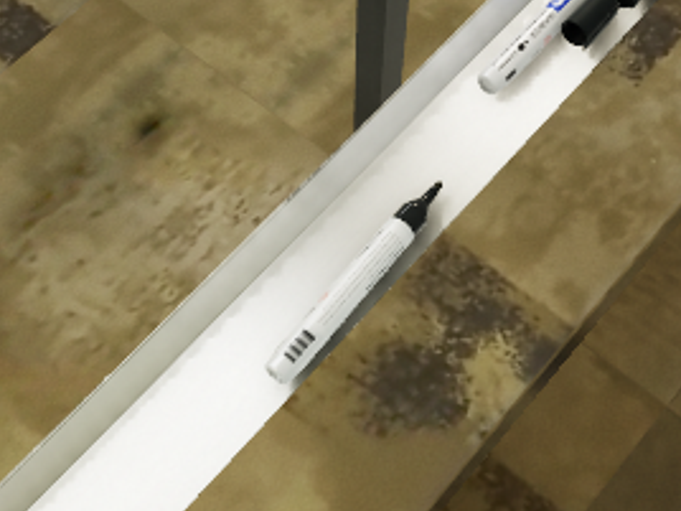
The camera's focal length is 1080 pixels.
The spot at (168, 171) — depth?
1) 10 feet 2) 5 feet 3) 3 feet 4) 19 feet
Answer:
2
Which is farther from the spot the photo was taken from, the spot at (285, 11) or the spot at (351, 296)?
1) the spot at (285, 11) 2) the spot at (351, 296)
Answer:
1
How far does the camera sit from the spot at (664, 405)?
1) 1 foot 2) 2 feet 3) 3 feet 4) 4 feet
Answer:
4
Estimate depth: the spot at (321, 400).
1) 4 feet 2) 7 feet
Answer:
1
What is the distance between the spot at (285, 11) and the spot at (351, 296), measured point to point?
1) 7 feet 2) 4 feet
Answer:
2
